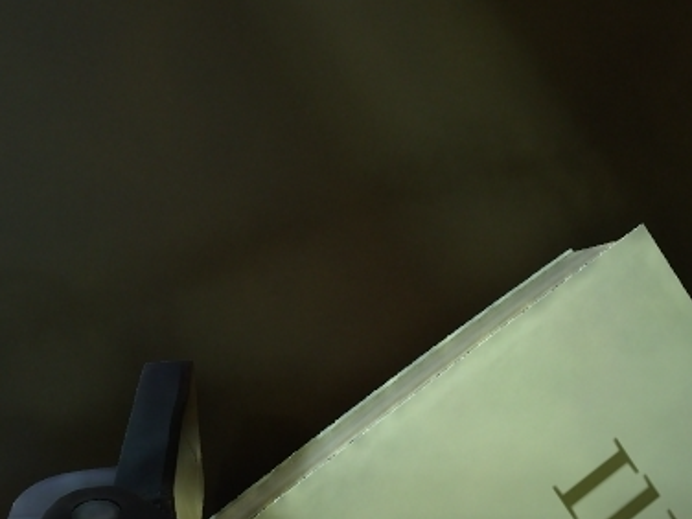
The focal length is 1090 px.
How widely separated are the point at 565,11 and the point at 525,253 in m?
0.043

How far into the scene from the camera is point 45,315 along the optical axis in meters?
0.172

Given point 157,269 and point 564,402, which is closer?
point 564,402

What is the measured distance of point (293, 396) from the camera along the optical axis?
0.173 meters

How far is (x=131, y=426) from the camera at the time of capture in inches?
5.29

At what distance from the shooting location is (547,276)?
170mm

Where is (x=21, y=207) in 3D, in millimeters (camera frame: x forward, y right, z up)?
(175, -53, 9)

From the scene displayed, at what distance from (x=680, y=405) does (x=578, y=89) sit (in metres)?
0.060

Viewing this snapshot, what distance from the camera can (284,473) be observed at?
0.163 meters

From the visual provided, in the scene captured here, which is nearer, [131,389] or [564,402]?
[564,402]

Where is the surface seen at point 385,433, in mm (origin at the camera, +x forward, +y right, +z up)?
(143, 5, -23)

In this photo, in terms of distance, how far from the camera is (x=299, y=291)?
0.176 meters

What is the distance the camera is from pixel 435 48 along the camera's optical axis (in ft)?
0.606

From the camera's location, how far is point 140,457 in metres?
0.126

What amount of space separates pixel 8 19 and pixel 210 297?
5.8cm

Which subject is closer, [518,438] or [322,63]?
[518,438]

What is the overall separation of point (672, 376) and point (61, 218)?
0.318 feet

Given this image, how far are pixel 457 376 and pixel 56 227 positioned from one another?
7.2 centimetres

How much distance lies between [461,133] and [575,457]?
6.0 cm

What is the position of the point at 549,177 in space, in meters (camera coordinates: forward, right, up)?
(0.183, 0.034, 0.014)

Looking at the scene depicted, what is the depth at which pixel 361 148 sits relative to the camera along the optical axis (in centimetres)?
18.1
